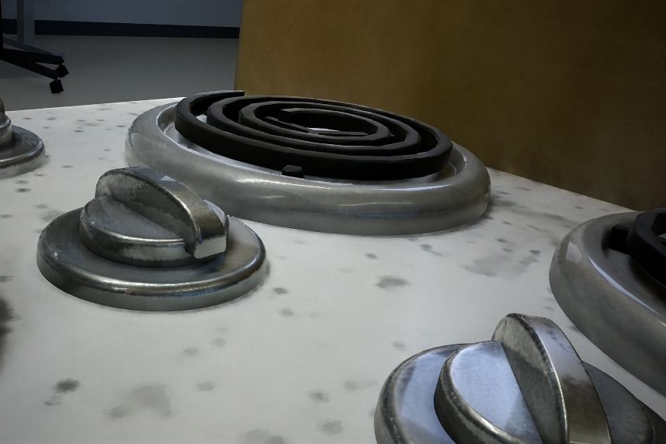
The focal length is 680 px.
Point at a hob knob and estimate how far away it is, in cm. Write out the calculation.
Pixel: (119, 219)
Opposite edges: (84, 205), (228, 234)
Apparent size = √((228 - 84)² + (234 - 205)²) = 147 px
Real size ≈ 3.5 cm
Distance from the camera = focal length × real size / apparent size = 680 × 3.5 / 147 = 16.2 cm
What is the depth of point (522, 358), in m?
0.11
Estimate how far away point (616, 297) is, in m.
0.15
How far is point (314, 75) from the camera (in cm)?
34.5
